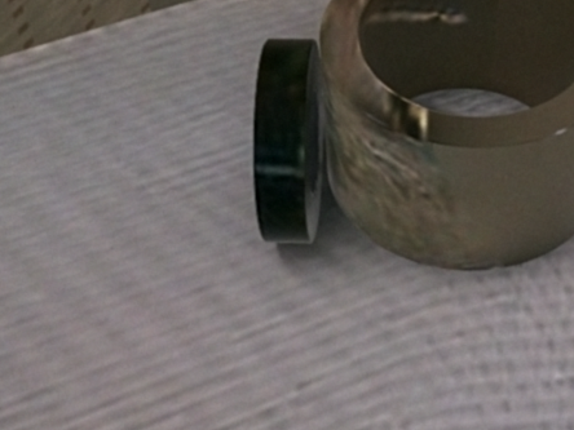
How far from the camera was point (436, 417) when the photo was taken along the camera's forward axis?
1.187 feet

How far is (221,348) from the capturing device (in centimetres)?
38.4

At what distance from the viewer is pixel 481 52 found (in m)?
0.436

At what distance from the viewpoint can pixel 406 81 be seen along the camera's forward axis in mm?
442

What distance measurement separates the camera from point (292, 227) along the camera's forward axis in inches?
14.77

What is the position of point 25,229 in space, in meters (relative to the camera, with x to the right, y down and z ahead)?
(-0.092, 0.005, 0.422)

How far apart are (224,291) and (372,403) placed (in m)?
0.067

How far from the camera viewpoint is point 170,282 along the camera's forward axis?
1.321ft

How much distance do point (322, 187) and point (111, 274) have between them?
0.081m

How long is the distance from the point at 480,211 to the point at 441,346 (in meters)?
0.046

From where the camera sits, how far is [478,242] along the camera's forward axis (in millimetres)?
384

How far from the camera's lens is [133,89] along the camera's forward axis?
464mm

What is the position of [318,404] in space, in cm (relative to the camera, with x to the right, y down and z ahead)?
(1.0, 6.0, 36.8)

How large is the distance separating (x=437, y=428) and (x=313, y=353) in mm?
48

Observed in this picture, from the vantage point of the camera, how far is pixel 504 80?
0.443 metres

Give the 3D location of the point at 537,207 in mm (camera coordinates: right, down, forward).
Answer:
(81, -3, 375)
